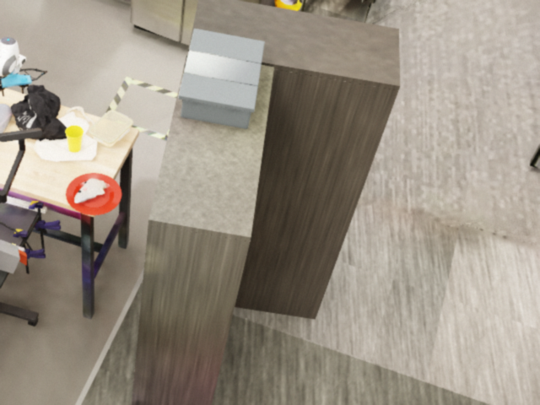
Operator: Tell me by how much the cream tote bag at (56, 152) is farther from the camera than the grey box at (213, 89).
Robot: Something like 0.99 m.
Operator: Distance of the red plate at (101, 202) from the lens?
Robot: Its depth is about 4.41 m.
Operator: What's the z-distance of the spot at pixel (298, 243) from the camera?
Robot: 4.84 m, roughly.
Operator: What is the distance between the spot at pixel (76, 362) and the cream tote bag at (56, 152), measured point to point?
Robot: 1.18 m or so.
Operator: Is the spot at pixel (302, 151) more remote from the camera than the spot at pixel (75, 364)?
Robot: No.
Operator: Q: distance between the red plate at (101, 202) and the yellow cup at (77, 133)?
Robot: It comes to 0.40 m.
